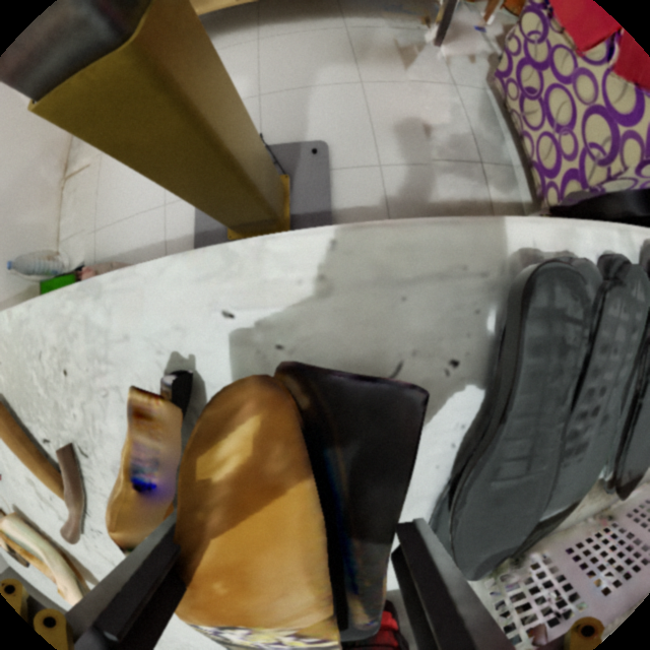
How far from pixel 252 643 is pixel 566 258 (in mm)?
272

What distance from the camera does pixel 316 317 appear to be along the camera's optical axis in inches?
6.54

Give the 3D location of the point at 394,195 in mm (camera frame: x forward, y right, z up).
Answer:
(831, 218, 406)

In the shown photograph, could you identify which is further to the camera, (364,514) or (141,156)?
(141,156)

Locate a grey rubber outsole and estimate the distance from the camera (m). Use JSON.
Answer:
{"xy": [521, 472], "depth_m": 0.136}

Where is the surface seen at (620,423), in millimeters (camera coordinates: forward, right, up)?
(154, 268, -89)

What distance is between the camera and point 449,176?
81.4 cm

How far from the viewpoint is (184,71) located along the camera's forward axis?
19.8 centimetres

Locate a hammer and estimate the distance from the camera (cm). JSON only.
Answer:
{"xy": [62, 484], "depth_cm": 17.9}

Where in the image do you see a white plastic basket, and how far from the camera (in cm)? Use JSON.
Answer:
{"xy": [545, 549], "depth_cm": 15.9}

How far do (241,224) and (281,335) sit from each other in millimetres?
663

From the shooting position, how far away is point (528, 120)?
56.8 cm

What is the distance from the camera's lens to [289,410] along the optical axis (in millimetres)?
101

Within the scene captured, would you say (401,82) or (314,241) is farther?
(401,82)

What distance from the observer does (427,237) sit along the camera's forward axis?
15.9cm

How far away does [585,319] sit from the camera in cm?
11.7

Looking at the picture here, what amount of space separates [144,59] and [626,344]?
0.452 metres

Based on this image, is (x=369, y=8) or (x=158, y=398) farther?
(x=369, y=8)

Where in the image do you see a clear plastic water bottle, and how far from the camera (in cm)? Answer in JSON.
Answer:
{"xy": [58, 267], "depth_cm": 83.6}

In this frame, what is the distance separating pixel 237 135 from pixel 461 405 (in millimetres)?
476

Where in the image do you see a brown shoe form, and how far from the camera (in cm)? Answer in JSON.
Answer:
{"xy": [150, 485], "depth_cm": 13.1}

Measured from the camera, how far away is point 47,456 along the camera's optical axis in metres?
0.193
